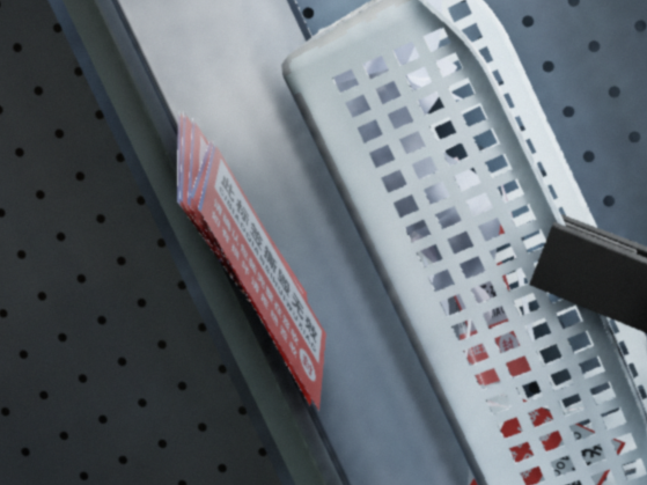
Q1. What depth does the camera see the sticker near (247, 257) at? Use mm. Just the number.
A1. 710

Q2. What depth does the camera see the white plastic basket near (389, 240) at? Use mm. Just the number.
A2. 861

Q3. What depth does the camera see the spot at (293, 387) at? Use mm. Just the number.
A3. 729

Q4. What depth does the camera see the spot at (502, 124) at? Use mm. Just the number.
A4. 837

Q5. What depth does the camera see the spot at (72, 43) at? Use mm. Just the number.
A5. 719

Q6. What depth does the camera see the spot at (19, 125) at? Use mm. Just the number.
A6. 1039

